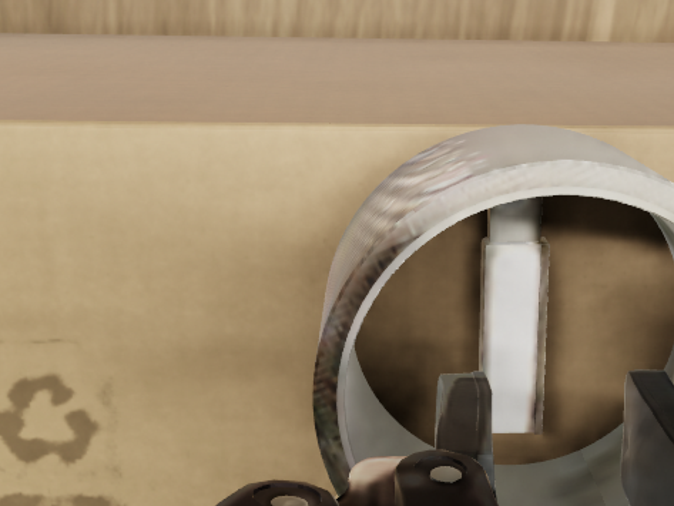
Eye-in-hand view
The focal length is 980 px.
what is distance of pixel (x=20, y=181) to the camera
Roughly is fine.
22 cm
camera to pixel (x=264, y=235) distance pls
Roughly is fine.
22 cm
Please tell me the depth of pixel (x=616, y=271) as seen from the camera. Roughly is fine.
22 cm
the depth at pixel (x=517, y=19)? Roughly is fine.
46 cm
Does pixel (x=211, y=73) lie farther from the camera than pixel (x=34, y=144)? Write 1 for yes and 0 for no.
1
